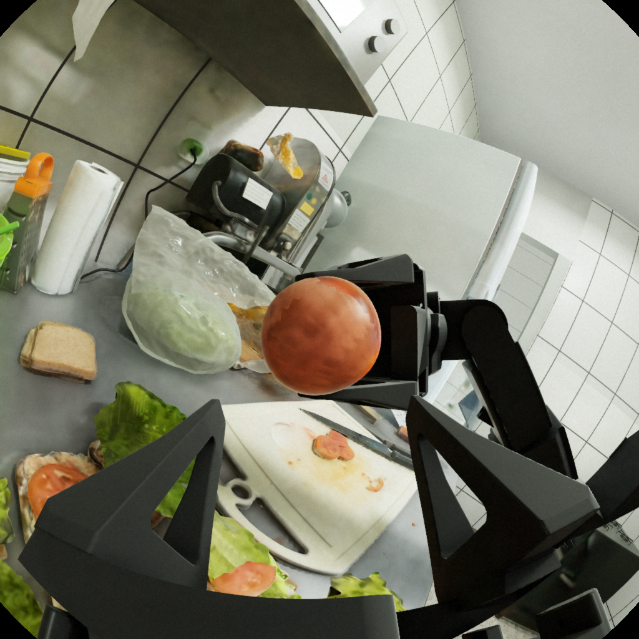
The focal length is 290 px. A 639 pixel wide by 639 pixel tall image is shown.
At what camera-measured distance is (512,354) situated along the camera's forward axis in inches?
9.11

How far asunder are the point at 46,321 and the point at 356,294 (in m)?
0.401

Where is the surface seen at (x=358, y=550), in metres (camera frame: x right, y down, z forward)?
(0.044, 0.261, 0.260)

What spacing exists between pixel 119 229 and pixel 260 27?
1.800 ft

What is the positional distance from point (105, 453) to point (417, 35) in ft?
5.391

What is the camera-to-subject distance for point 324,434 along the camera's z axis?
48.1cm

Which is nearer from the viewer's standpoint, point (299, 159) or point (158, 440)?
point (158, 440)

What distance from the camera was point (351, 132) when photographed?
96.0 cm

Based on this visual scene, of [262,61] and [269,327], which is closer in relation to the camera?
[269,327]

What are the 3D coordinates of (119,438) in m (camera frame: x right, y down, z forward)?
(-0.171, 0.102, 0.197)

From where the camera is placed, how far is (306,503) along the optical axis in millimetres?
301

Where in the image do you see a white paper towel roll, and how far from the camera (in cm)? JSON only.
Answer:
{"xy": [86, 193], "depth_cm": 30.0}

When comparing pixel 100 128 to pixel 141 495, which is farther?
pixel 100 128

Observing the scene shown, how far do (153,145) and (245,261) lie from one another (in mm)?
374

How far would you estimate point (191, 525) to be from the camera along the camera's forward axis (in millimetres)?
75

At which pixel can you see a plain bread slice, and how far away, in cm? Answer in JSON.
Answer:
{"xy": [58, 354], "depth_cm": 24.7}

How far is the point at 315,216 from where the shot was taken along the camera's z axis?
791 mm

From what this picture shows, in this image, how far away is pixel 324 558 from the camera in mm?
230

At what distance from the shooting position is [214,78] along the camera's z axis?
52.2 cm
